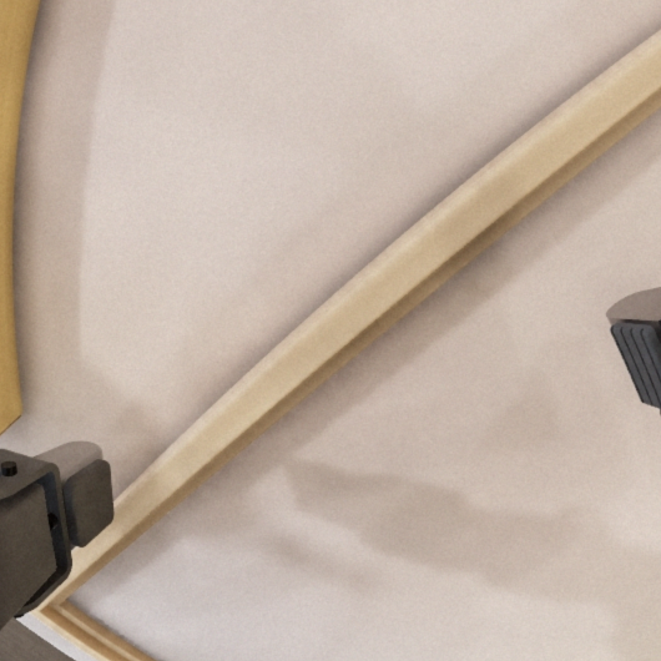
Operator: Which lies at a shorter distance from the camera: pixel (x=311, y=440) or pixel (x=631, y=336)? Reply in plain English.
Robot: That would be pixel (x=631, y=336).
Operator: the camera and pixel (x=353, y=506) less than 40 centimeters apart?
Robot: Yes.
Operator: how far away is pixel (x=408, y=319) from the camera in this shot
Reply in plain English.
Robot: 14.6 centimeters or so.
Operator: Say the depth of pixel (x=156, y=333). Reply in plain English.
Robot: I'd estimate 15.4 centimeters.
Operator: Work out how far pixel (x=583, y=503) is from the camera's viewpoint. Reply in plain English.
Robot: About 16.5 centimeters.
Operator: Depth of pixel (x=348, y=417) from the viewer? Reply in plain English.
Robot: Roughly 15.9 centimeters from the viewpoint.
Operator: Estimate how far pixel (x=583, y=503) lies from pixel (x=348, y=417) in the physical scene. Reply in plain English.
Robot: Approximately 9.9 centimeters.
